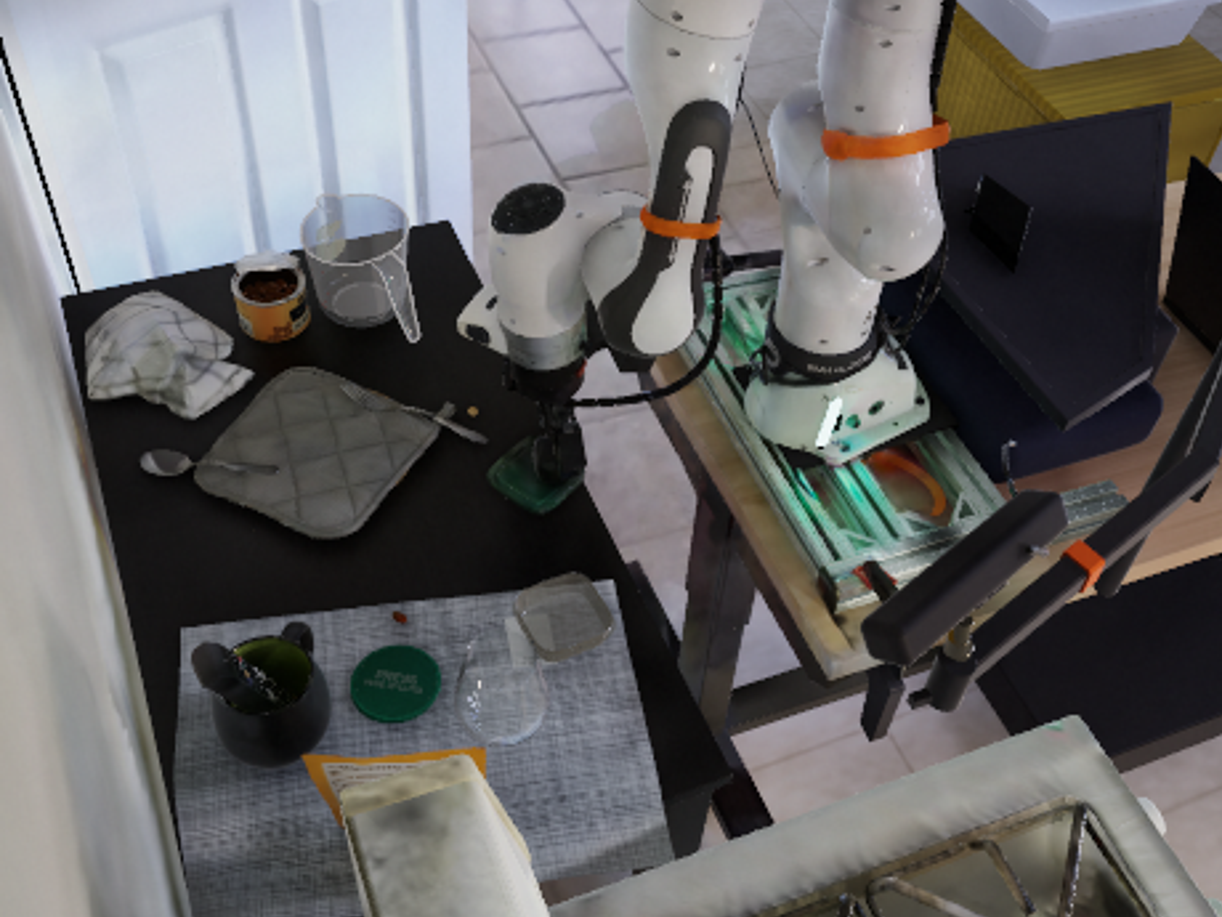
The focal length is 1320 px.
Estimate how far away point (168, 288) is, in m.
1.664
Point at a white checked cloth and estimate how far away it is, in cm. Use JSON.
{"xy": [184, 346], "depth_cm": 152.5}
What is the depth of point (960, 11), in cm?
297.3
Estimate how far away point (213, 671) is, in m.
1.122
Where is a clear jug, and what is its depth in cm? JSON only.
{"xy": [378, 288], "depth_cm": 159.5}
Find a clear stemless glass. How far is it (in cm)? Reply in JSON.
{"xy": [498, 660], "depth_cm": 129.7}
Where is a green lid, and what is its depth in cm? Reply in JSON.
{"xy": [378, 687], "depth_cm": 130.3}
